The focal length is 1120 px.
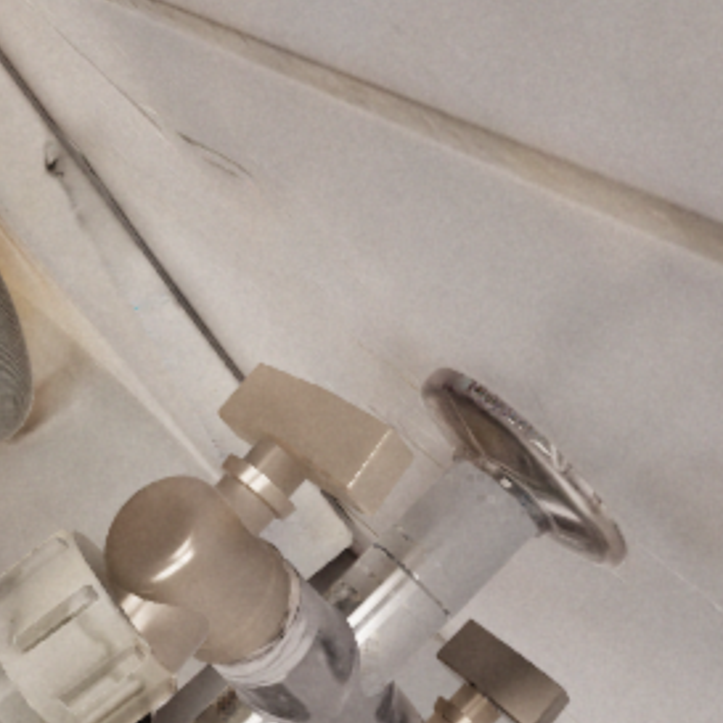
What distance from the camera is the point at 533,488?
0.23m

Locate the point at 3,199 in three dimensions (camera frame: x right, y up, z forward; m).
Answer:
(-0.139, 0.063, 0.420)

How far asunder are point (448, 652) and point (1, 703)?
121 mm

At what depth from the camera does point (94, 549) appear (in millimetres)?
198

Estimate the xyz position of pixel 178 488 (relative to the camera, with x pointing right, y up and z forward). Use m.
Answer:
(-0.031, -0.022, 0.190)

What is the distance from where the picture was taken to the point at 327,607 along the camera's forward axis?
0.715 feet

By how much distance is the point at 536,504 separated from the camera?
23.0cm

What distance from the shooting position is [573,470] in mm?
217

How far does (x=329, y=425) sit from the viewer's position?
0.19 meters

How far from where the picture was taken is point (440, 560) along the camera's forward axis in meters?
0.23

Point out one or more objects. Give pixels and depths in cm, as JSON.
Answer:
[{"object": "valve handle", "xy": [295, 419], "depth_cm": 19.8}, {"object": "chrome wall tap", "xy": [226, 613], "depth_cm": 18.9}]

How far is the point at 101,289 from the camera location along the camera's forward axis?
0.46 meters
